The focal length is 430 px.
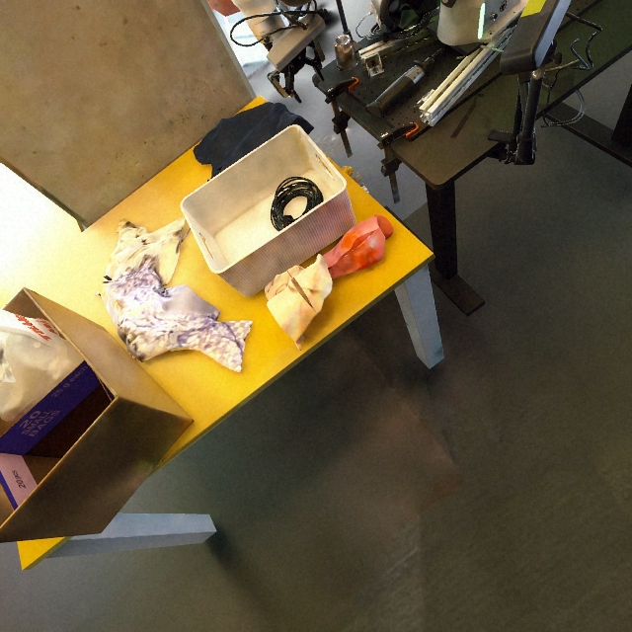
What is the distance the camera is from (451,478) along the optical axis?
5.039ft

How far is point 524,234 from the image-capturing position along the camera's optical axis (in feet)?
6.00

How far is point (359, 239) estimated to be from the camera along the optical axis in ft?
3.36

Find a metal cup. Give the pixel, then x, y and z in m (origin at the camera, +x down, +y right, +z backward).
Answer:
(344, 56), at (-0.735, 0.080, -1.211)

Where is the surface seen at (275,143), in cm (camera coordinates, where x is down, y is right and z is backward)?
(-46.1, -11.0, -114.4)

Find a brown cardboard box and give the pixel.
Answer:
(91, 485)

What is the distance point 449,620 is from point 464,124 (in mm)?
1481

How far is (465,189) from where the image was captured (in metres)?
2.01

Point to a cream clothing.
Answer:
[289,298]

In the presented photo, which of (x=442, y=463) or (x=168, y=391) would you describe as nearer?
(x=168, y=391)

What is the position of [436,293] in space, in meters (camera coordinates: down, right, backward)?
(-0.096, 0.522, -1.843)

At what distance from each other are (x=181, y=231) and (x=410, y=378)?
1.03 meters

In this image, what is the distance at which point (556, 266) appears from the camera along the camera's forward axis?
173.1cm

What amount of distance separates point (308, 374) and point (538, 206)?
4.076ft

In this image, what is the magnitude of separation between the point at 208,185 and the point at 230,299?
0.31m

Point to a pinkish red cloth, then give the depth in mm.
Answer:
(372, 233), 1016 mm

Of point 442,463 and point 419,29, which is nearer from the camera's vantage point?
point 419,29

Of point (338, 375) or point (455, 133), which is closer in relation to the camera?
point (455, 133)

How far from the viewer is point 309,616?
4.915ft

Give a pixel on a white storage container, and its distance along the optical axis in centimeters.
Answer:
(246, 231), 123.9 centimeters

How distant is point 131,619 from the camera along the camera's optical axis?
168.4 cm

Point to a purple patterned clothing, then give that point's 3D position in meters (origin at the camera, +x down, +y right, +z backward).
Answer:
(161, 311), at (-0.012, -0.419, -1.157)

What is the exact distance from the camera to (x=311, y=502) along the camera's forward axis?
1.65 meters
